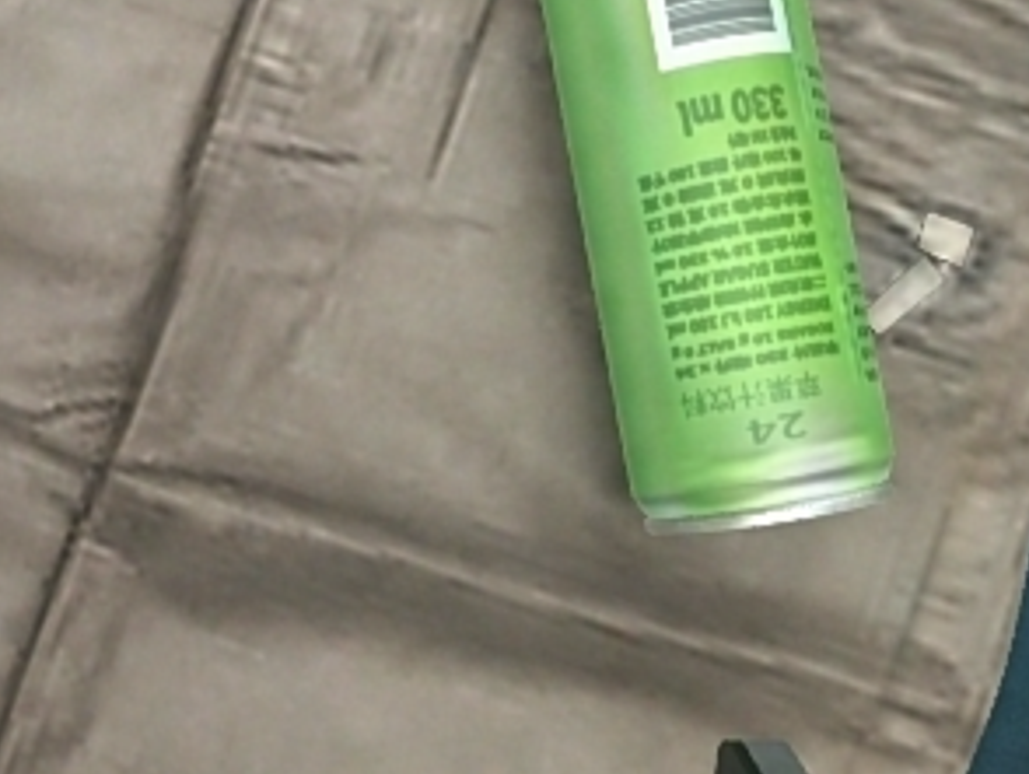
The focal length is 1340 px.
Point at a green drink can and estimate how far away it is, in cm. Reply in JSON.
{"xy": [750, 138], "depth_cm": 27.5}
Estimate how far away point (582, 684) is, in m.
0.327
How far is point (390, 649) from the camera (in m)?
0.329
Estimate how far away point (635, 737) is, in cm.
32.7
